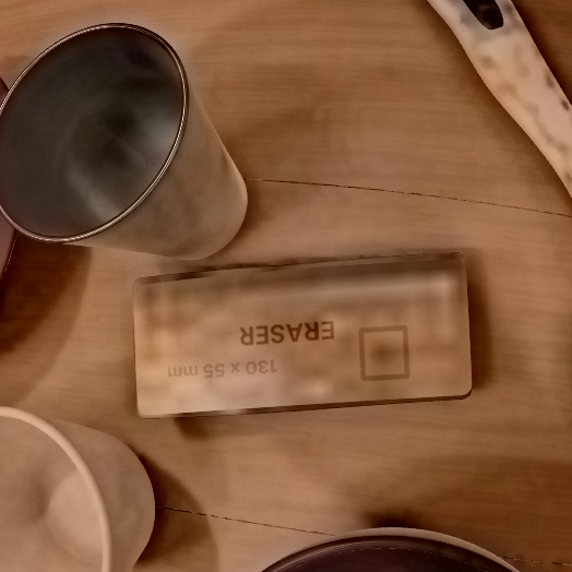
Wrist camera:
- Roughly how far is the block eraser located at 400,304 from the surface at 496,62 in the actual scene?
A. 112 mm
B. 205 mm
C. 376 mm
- A.
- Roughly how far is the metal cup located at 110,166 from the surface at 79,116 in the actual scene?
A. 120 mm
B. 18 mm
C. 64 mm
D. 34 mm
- D.
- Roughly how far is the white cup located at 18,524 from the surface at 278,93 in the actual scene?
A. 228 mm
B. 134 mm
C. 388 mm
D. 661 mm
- A.
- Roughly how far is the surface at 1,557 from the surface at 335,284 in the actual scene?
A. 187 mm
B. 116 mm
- A.
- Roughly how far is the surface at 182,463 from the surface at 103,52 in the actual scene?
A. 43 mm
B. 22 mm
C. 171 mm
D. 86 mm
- C.
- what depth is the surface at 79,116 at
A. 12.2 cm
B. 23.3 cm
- B.
